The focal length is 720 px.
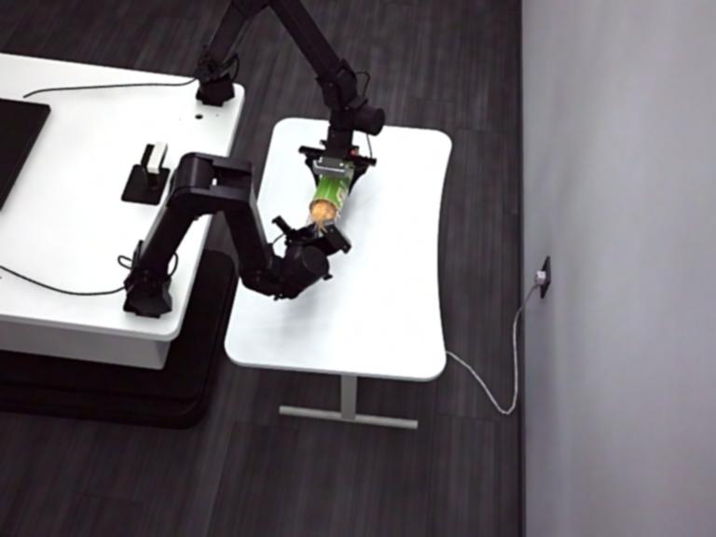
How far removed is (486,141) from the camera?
2751mm

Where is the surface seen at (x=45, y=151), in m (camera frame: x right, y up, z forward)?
(-0.709, 0.265, 1.625)

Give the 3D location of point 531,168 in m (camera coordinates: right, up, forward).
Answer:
(0.585, 0.337, 2.409)

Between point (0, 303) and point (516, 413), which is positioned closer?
point (0, 303)

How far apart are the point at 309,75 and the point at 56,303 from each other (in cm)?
181.5

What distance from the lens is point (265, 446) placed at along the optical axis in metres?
2.030

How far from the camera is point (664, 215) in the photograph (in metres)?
1.127

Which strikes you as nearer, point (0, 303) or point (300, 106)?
point (0, 303)

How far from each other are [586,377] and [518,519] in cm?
63.9

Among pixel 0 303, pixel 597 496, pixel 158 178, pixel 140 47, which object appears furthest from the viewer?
pixel 140 47

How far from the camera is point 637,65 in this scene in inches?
53.58

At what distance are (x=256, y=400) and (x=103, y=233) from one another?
795mm

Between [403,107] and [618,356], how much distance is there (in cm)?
179.1

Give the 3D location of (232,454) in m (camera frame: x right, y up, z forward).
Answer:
(-0.352, -0.523, 2.013)

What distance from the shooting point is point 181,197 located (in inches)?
43.14

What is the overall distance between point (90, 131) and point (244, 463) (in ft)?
3.193

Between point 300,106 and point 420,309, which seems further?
point 300,106

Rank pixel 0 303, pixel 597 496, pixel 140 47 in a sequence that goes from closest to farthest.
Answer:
pixel 597 496, pixel 0 303, pixel 140 47

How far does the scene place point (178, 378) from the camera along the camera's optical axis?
194.9 centimetres

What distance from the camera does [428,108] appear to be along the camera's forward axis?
112.19 inches

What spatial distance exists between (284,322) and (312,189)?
373 millimetres

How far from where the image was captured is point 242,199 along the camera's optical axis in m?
1.108

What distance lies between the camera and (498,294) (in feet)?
7.692
